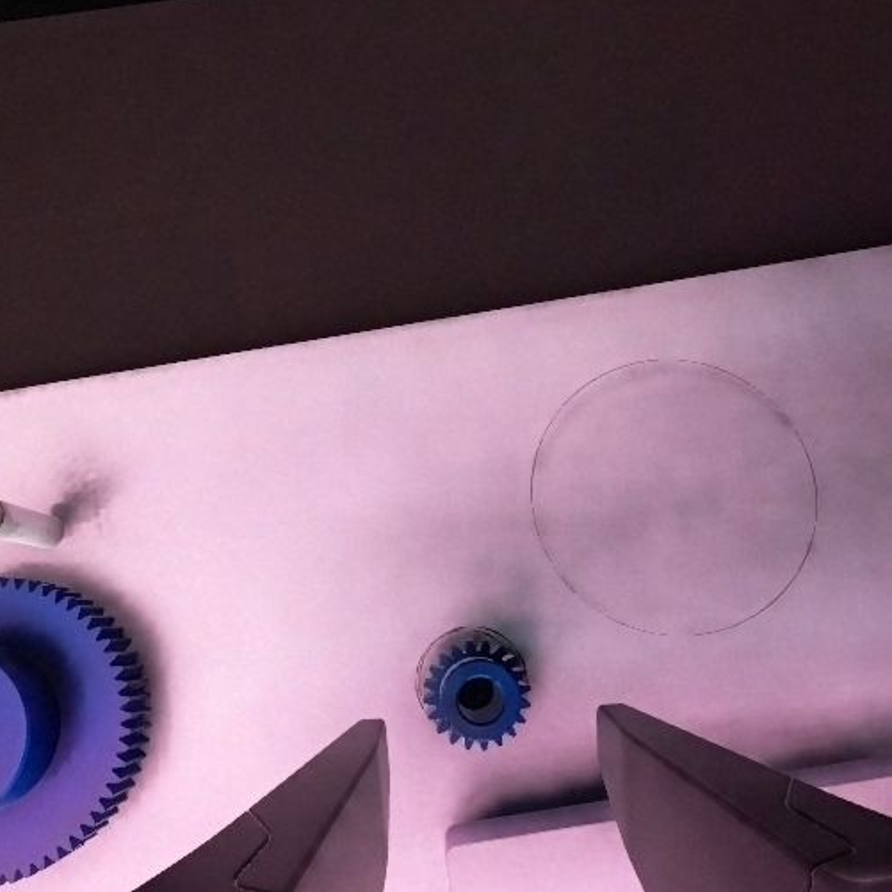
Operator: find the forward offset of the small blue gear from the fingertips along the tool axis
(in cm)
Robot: 1.7 centimeters
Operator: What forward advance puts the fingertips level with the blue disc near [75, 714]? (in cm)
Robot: 2.6 centimeters
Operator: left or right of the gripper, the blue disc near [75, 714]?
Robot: left
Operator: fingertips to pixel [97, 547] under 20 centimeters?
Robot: yes
